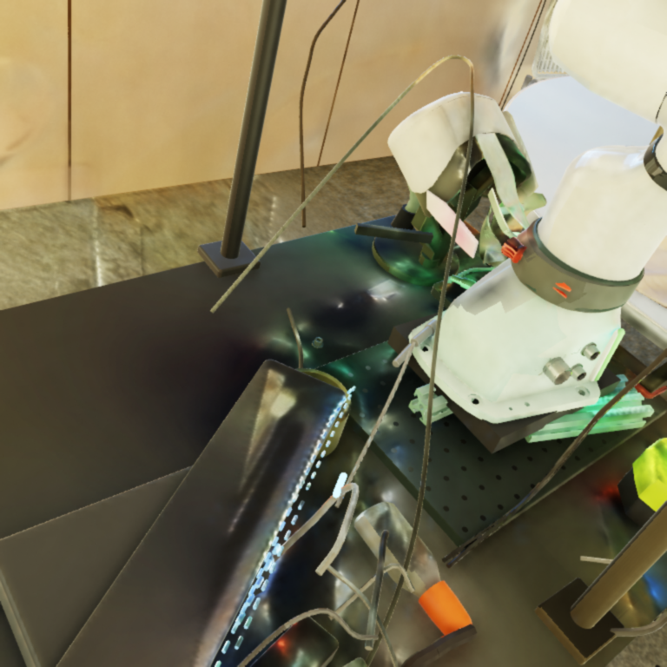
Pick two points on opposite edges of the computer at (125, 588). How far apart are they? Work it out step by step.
Physical size ~ 25.8 cm
Endpoints: (23, 658), (314, 461)
Apparent size = sqrt((314 - 23)**2 + (658 - 461)**2) = 351 px
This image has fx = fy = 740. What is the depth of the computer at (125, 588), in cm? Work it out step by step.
Depth = focal length * physical size / apparent size = 740 * 25.8 / 351 = 54.4 cm
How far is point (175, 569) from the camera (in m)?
0.53
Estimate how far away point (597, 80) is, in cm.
63.4
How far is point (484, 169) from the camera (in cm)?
93.6
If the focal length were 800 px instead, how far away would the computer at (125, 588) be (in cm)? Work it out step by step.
Depth = focal length * physical size / apparent size = 800 * 25.8 / 351 = 58.8 cm
